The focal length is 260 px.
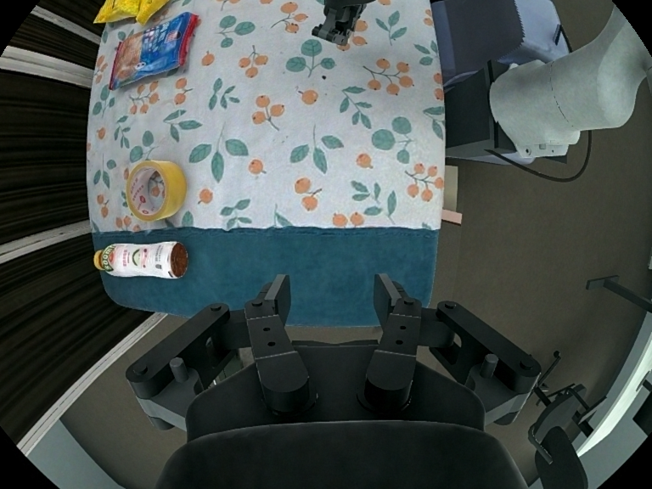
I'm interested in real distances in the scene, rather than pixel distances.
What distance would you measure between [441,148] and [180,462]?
0.443 m

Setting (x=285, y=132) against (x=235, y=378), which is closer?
(x=235, y=378)

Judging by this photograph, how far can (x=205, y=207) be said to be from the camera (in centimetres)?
39.3

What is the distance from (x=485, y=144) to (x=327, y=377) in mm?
528

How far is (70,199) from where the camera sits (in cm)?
52.1

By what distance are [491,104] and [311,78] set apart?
12.12 inches

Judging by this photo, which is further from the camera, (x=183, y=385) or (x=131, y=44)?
(x=131, y=44)

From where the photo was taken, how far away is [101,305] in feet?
1.420

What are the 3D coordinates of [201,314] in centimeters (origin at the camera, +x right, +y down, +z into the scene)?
(-5.4, 3.0, 10.0)

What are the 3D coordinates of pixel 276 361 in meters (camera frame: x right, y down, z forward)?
(-0.013, 0.031, 0.064)

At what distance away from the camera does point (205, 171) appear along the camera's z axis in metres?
0.380

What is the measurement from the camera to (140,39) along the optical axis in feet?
0.917

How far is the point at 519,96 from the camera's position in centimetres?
27.1

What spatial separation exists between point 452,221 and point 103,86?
3.771 ft

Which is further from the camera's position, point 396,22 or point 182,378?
point 396,22

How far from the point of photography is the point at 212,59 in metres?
0.329

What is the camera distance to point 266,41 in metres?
0.325
